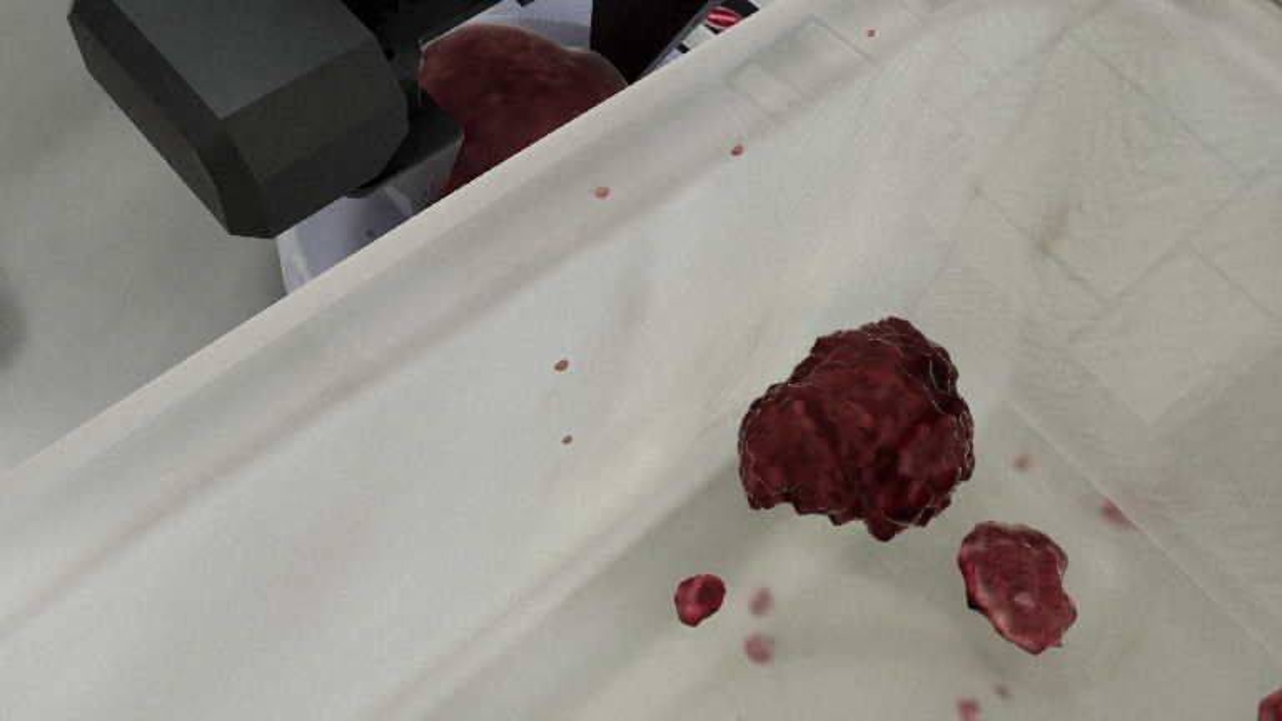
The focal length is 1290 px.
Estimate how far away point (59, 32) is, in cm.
41.8
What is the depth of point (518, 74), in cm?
32.4
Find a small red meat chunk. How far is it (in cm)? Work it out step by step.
Location: (999, 581)
Endpoints: (1003, 520), (1033, 655)
Span in the image = √((1033 − 1003)² + (655 − 520)²) = 138 px
True span ≈ 3.8 cm
Depth = focal length × true span / span in the image = 1290 × 3.8 / 138 = 35.5 cm
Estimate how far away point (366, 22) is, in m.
0.26
